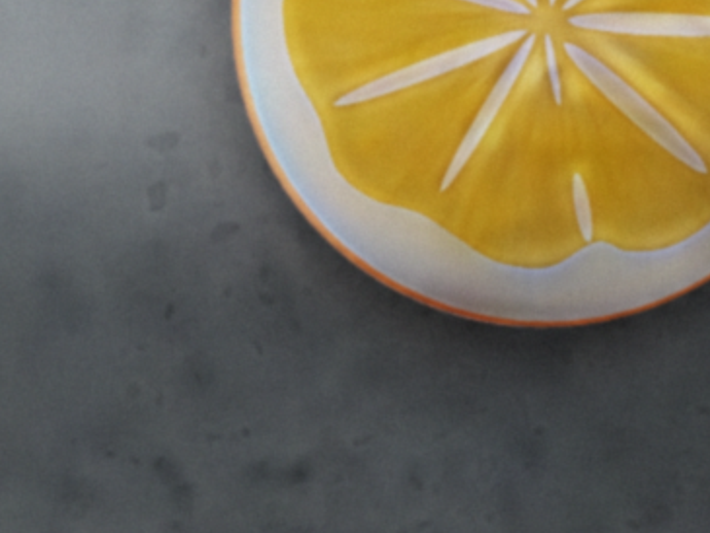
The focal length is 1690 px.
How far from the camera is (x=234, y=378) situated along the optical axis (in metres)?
0.154

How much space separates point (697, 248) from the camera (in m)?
0.154

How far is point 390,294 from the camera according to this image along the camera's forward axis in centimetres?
15.5

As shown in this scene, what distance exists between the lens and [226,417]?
0.504 feet

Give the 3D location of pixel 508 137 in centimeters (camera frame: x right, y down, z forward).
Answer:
(1.3, -1.1, 15.1)

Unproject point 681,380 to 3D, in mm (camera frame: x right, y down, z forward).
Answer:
(30, 10, 158)

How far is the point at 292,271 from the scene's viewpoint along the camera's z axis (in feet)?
0.504

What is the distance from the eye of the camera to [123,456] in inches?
6.02

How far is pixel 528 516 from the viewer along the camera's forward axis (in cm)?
15.7

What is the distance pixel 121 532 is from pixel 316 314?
27mm

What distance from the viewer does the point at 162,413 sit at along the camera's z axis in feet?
0.502

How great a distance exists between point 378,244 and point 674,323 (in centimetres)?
2.9

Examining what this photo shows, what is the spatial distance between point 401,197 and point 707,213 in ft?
0.089

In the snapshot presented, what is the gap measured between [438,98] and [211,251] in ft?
0.080
